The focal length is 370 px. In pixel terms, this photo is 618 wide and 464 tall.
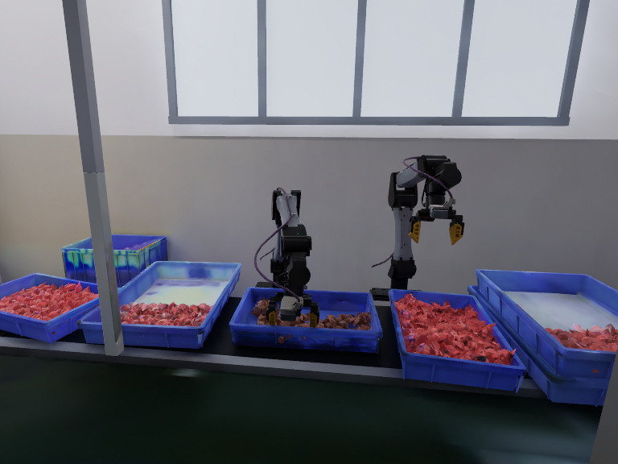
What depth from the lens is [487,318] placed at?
114.2 cm

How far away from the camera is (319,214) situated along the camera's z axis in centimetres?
255.4

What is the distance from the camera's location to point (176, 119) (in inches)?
95.32

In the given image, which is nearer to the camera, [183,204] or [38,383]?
[38,383]

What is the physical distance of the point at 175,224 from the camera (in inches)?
104.07

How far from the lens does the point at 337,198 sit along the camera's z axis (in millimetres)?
2519

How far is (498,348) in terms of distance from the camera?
0.993 m

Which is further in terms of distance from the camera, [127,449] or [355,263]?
[355,263]

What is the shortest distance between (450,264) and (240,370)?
1952 millimetres

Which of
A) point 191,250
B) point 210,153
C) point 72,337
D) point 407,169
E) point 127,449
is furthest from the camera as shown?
point 191,250

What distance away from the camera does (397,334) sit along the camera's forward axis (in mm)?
1035

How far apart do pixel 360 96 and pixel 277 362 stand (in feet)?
5.959

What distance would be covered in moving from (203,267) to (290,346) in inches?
25.15

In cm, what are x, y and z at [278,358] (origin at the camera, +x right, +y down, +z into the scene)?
(-8.7, 34.6, 102.5)

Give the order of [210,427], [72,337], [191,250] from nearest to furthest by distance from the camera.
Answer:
[210,427]
[72,337]
[191,250]

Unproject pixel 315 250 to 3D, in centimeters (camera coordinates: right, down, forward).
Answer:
(4.4, 13.1, 261.7)

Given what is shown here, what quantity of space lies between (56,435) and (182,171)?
201.1cm

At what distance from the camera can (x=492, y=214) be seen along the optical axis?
247.5 cm

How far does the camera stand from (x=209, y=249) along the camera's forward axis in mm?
2670

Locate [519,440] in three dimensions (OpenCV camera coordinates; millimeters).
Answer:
(440, 436, 809)

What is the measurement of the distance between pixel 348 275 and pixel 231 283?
1.414 meters

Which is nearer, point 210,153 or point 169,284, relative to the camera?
point 169,284

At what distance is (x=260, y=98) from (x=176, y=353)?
5.857 feet
